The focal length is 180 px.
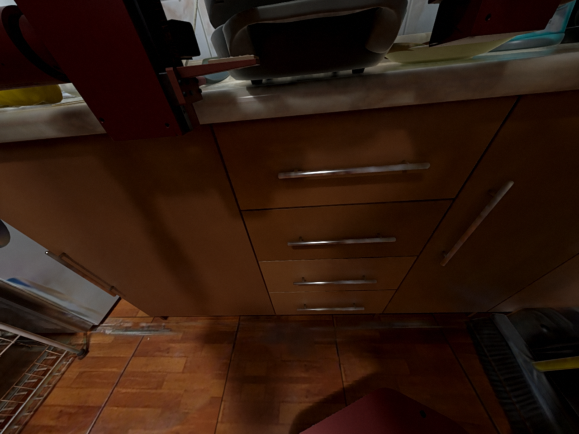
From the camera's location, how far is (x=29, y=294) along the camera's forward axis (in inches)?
26.22

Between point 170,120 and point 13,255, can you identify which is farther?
point 13,255

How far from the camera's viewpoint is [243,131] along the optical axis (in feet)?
0.928

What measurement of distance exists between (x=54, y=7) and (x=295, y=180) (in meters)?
0.287

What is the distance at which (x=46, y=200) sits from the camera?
383mm

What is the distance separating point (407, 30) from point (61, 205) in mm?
1032

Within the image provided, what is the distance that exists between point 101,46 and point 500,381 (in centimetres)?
125.7

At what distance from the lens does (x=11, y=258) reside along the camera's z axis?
2.059 feet

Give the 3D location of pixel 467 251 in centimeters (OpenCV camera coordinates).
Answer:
(47.2, 9.2, 46.6)

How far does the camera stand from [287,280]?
0.579 metres

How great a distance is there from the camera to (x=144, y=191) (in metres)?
0.361

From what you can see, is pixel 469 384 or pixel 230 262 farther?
pixel 469 384

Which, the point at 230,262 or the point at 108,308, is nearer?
the point at 230,262

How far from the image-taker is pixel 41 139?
0.301 meters

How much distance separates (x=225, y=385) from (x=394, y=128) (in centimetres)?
98.8

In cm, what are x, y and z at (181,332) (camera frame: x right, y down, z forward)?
(-51.7, 55.6, 84.2)

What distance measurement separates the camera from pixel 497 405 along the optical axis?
59.0cm
